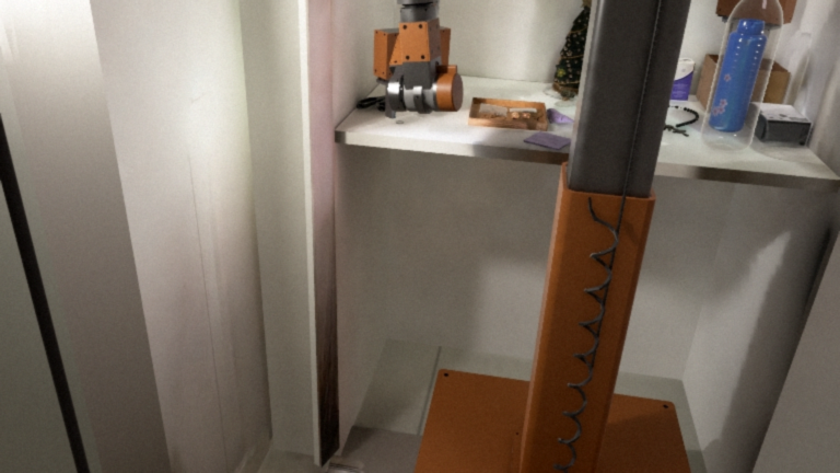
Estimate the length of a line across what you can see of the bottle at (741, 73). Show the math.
Actual span ≈ 9.3 cm
Edge pixels: (716, 66), (767, 80)
Apparent span = sqrt((767 - 716)^2 + (80 - 66)^2) = 53 px
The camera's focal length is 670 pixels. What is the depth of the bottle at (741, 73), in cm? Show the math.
Distance from the camera = focal length * actual span / apparent span = 670 * 9.3 / 53 = 117.6 cm
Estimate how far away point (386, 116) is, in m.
1.37
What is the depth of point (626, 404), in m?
1.56
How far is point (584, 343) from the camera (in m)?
1.14
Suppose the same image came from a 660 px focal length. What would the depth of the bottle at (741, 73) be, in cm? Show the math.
Distance from the camera = focal length * actual span / apparent span = 660 * 9.3 / 53 = 115.8 cm
